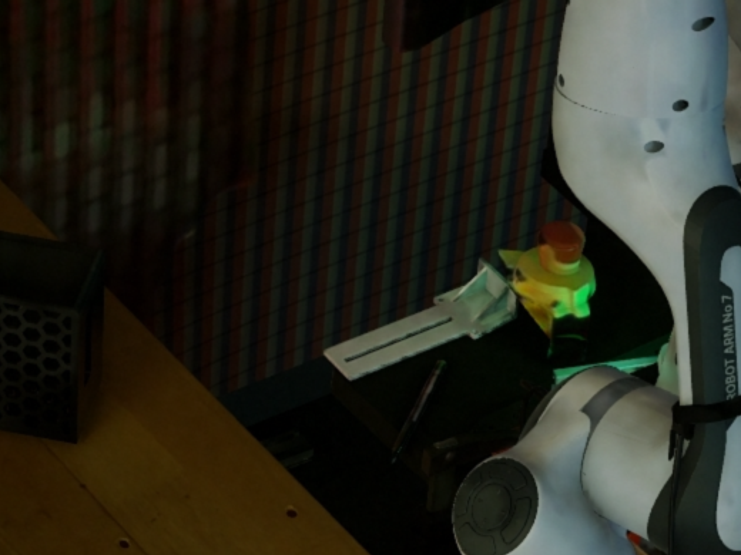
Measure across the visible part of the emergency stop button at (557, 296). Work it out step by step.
Actual size ≈ 11.3 cm
Endpoints: (538, 234), (578, 361)
Apparent size = √((578 − 538)² + (361 − 234)²) = 133 px
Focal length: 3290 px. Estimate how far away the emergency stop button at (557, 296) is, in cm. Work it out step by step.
Distance from the camera = focal length × actual size ÷ apparent size = 3290 × 11.3 ÷ 133 = 279.5 cm
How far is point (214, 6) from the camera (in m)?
3.317
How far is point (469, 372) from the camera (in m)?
2.733
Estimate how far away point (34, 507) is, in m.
2.498
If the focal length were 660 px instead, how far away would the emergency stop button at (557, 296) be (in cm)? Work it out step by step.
Distance from the camera = focal length × actual size ÷ apparent size = 660 × 11.3 ÷ 133 = 56.1 cm
